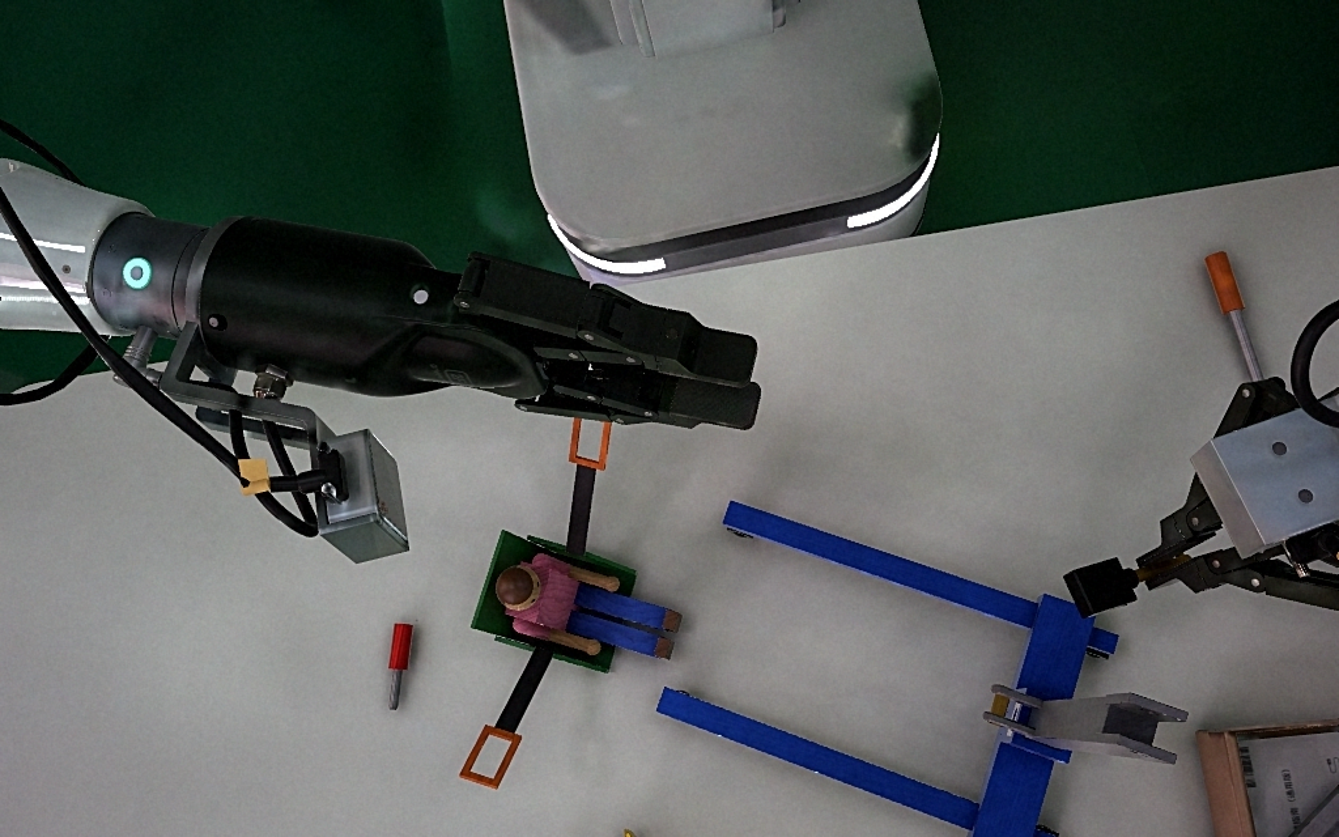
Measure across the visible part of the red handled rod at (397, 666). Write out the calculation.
True size ≈ 5.6 cm
Edges: (393, 709), (403, 623)
Apparent size = √((403 - 393)² + (709 - 623)²) = 87 px
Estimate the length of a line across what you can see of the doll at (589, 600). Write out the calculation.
True size ≈ 5.0 cm
Edges: (574, 648), (598, 573)
Apparent size = √((598 - 574)² + (648 - 573)²) = 79 px
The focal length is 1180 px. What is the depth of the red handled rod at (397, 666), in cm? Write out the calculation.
Depth = focal length · true size / apparent size = 1180 · 5.6 / 87 = 76.0 cm
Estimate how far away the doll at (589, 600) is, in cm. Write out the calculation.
Depth = focal length · true size / apparent size = 1180 · 5.0 / 79 = 74.7 cm
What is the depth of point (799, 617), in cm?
76.9
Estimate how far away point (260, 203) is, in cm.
175.0
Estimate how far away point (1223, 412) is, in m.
0.768
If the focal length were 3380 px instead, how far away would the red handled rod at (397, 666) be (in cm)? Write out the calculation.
Depth = focal length · true size / apparent size = 3380 · 5.6 / 87 = 217.6 cm
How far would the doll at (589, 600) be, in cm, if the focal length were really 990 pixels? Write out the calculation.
Depth = focal length · true size / apparent size = 990 · 5.0 / 79 = 62.7 cm
